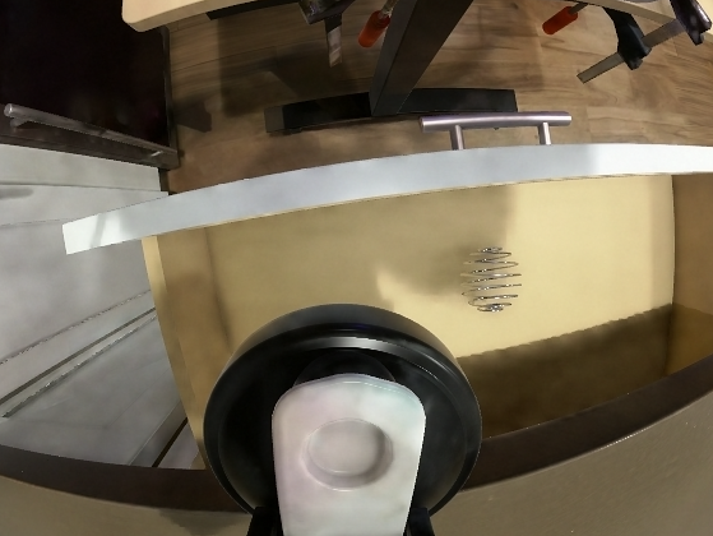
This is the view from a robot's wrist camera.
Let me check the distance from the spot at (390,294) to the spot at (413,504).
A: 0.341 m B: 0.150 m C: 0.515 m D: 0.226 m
D
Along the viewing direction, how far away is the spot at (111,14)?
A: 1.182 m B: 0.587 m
B
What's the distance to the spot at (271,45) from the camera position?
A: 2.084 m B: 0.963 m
B
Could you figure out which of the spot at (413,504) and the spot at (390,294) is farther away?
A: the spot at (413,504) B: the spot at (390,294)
B
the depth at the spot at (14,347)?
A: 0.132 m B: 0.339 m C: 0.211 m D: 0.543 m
B
